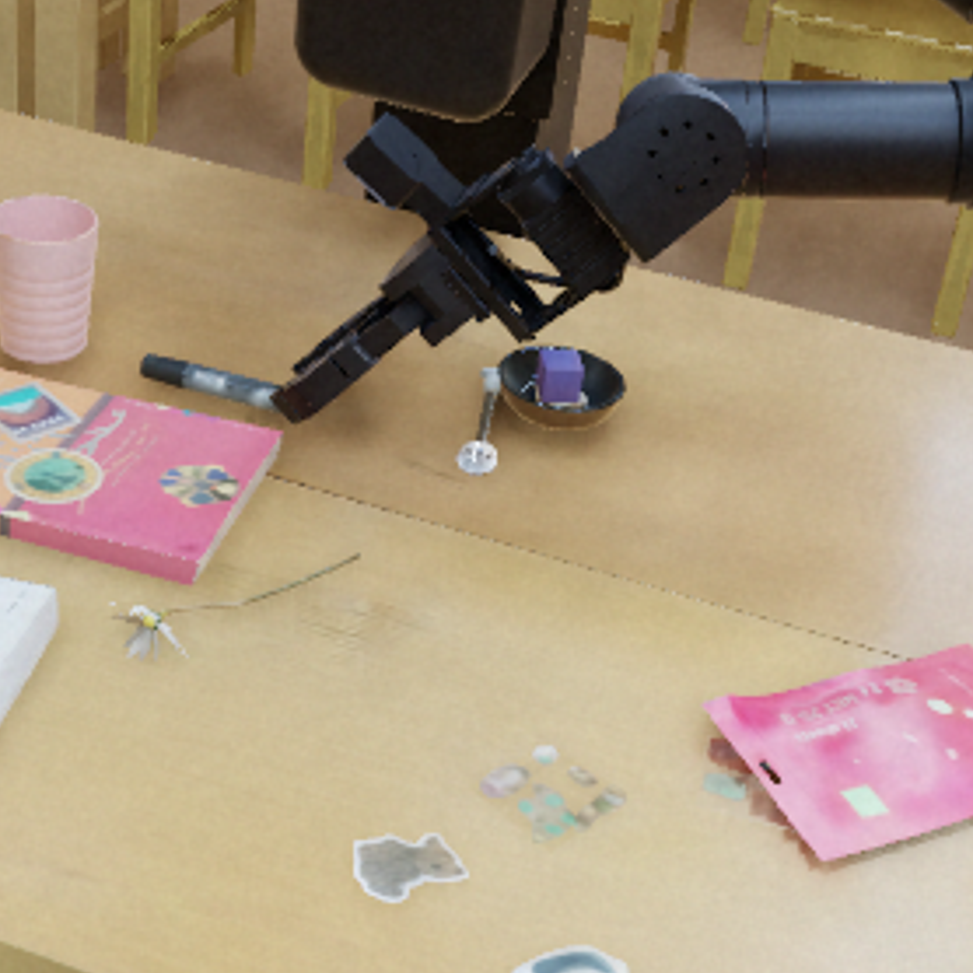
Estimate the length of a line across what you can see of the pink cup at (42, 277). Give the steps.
Actual span ≈ 12.3 cm
Edge pixels: (42, 196), (42, 364)
Span in the image = 364 - 196 = 168 px
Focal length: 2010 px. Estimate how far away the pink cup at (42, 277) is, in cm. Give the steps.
Depth = focal length × actual span / span in the image = 2010 × 12.3 / 168 = 147.2 cm
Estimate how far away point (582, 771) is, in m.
1.141
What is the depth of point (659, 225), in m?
1.216
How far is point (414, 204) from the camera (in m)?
1.298
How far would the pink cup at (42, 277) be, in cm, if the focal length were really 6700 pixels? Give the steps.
Depth = focal length × actual span / span in the image = 6700 × 12.3 / 168 = 490.5 cm
